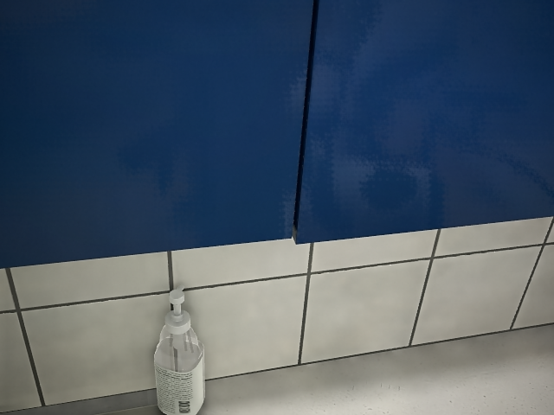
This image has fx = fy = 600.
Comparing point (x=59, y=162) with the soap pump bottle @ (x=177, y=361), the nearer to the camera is point (x=59, y=162).
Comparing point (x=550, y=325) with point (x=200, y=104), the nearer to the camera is point (x=200, y=104).
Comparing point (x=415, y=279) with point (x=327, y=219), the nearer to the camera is point (x=327, y=219).
